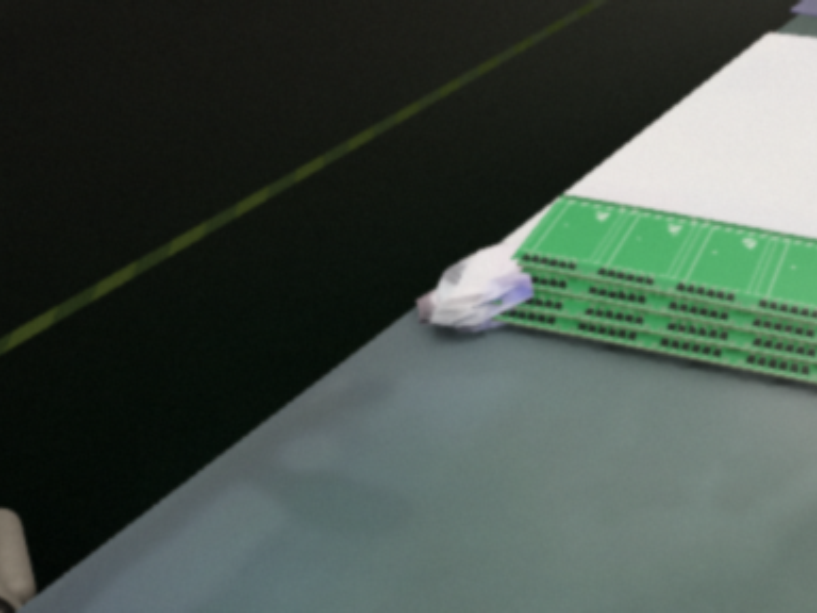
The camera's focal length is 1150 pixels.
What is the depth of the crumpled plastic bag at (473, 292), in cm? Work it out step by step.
Physical size ≈ 5.6 cm
Endpoints: (419, 311), (529, 274)
Apparent size = √((529 − 419)² + (311 − 274)²) = 116 px
Distance from the camera = focal length × physical size ÷ apparent size = 1150 × 5.6 ÷ 116 = 55.5 cm
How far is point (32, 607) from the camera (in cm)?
39.1
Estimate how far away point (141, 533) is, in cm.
42.2
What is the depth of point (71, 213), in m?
2.215
